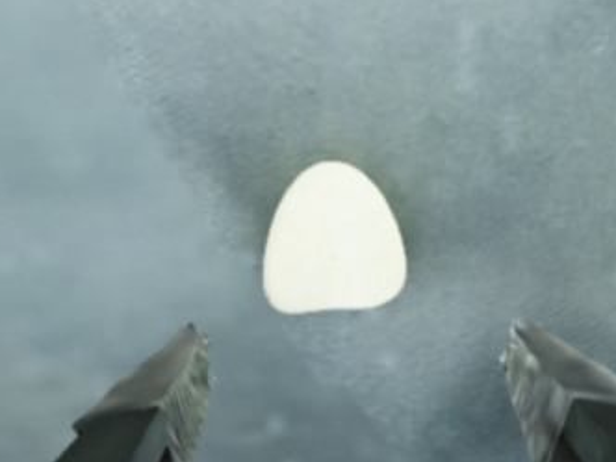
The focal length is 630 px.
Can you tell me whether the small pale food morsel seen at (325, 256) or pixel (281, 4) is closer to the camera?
pixel (281, 4)
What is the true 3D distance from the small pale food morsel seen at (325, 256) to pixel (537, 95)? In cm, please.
6.4 centimeters
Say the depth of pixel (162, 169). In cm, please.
15.6 centimeters
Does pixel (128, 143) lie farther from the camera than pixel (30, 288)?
nope
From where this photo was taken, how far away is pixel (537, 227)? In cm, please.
16.4 centimeters
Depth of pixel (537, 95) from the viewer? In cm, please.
14.0 centimeters
